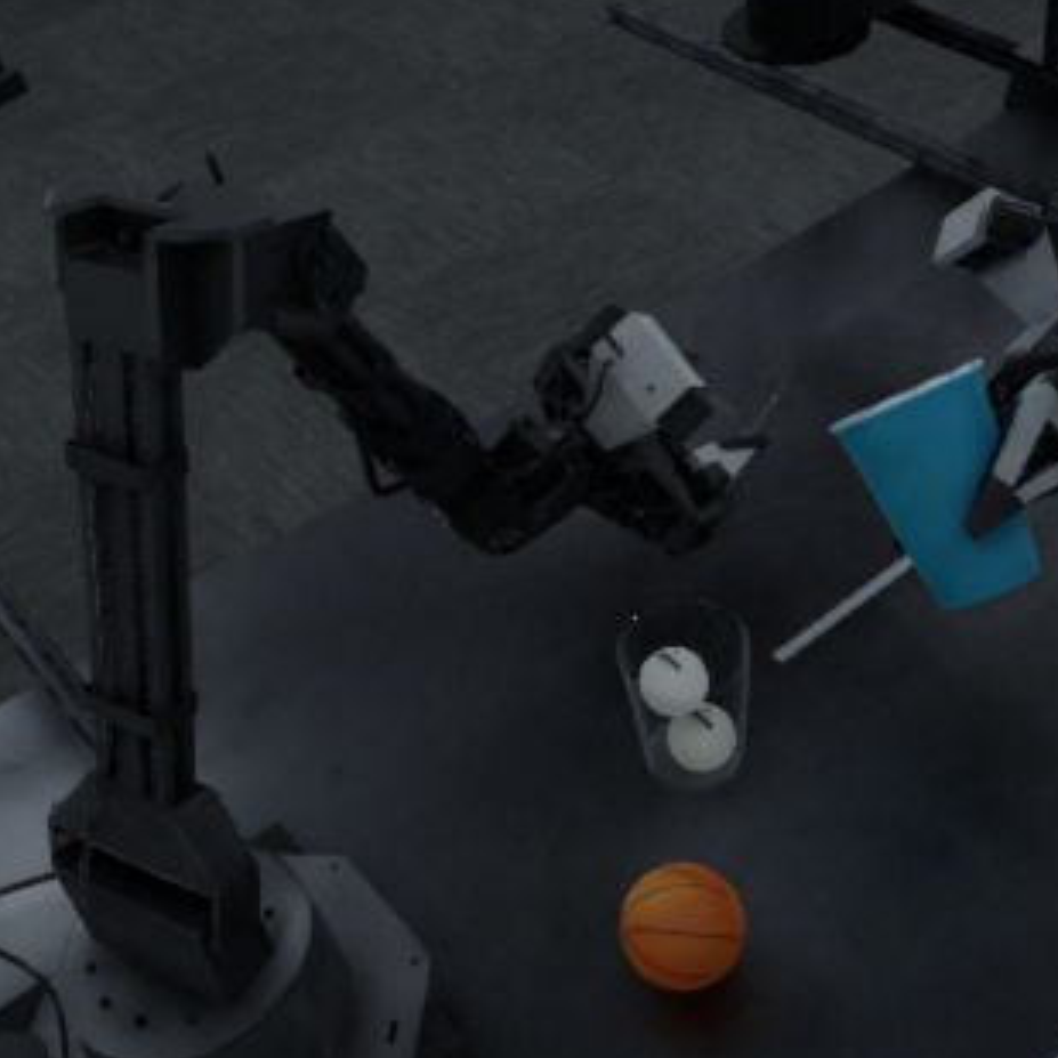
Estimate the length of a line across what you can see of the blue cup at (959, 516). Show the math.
Actual size ~ 11.9 cm
Edges: (904, 391), (994, 595)
Apparent size = sqrt((994 - 904)**2 + (595 - 391)**2) = 223 px
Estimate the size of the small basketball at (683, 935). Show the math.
Actual size ~ 6.2 cm
Edges: (683, 862), (683, 989)
Apparent size = 989 - 862 = 127 px
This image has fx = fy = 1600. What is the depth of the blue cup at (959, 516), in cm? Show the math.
Distance = focal length * actual size / apparent size = 1600 * 11.9 / 223 = 85.4 cm
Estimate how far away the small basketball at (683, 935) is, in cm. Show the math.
Distance = focal length * actual size / apparent size = 1600 * 6.2 / 127 = 78.1 cm
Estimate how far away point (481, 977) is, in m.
0.855
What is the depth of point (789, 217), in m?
2.708
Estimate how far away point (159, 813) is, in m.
0.696
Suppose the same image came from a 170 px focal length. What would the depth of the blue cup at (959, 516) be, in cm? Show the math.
Distance = focal length * actual size / apparent size = 170 * 11.9 / 223 = 9.1 cm
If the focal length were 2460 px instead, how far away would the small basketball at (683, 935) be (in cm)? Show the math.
Distance = focal length * actual size / apparent size = 2460 * 6.2 / 127 = 120.1 cm
